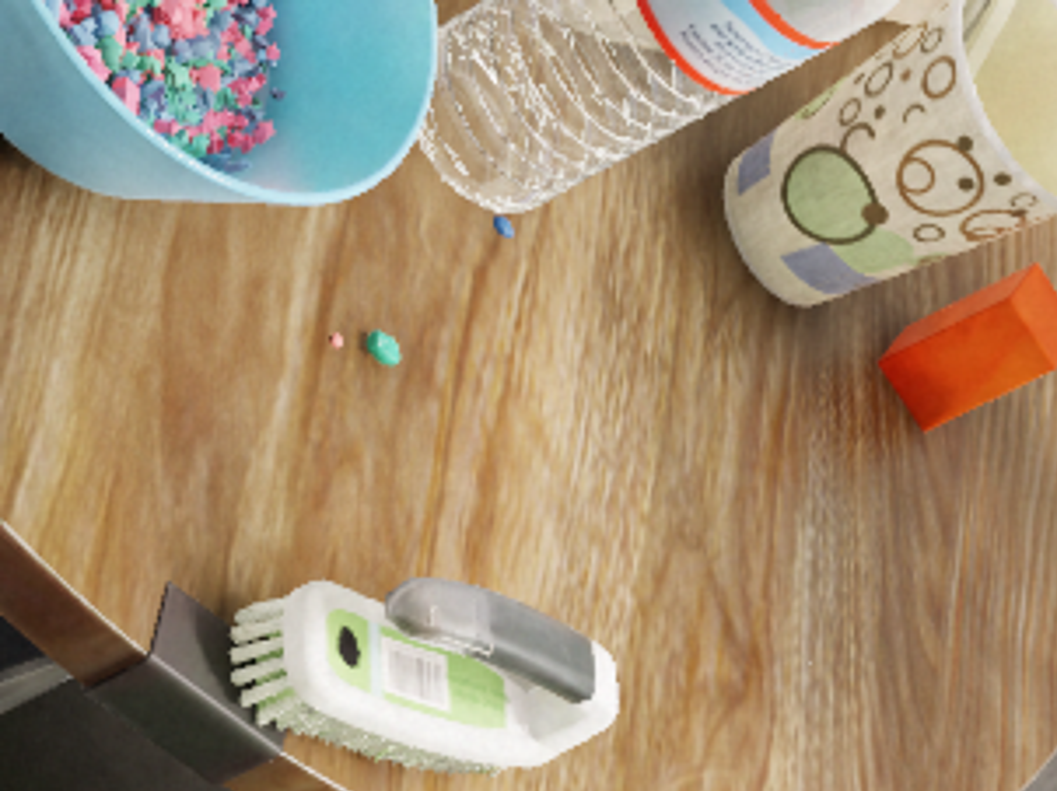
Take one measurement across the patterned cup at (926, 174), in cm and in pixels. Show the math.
Physical size ~ 7.0 cm
Opposite edges: (885, 49), (952, 254)
Apparent size = sqrt((952 - 885)**2 + (254 - 49)**2) = 216 px
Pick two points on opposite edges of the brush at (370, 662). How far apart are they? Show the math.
Physical size ~ 11.0 cm
Opposite edges: (231, 636), (615, 709)
Apparent size = sqrt((615 - 231)**2 + (709 - 636)**2) = 391 px
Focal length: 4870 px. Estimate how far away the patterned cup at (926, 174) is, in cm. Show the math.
Depth = focal length * physical size / apparent size = 4870 * 7.0 / 216 = 157.8 cm
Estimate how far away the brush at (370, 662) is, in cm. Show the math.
Depth = focal length * physical size / apparent size = 4870 * 11.0 / 391 = 137.0 cm
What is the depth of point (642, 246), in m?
1.57
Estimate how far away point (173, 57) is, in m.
1.39
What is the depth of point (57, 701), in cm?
248.4
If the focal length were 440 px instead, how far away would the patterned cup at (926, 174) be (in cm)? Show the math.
Depth = focal length * physical size / apparent size = 440 * 7.0 / 216 = 14.3 cm
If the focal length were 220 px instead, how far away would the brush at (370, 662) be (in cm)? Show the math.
Depth = focal length * physical size / apparent size = 220 * 11.0 / 391 = 6.2 cm
